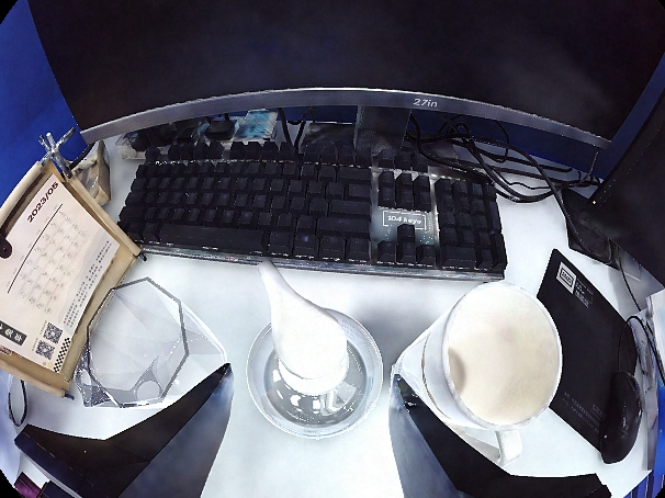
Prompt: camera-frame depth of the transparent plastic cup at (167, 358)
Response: roughly 0.211 meters

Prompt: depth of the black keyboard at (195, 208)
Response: roughly 0.263 meters

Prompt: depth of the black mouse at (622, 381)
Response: roughly 0.181 meters

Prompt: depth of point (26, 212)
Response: roughly 0.133 meters

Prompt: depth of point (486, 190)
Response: roughly 0.269 meters

